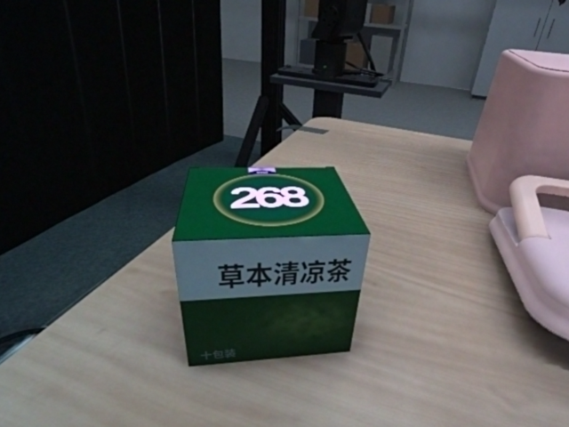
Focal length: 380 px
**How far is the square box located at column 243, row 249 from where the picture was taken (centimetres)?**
16.0 centimeters

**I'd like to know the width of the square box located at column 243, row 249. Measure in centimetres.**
8.2 centimeters

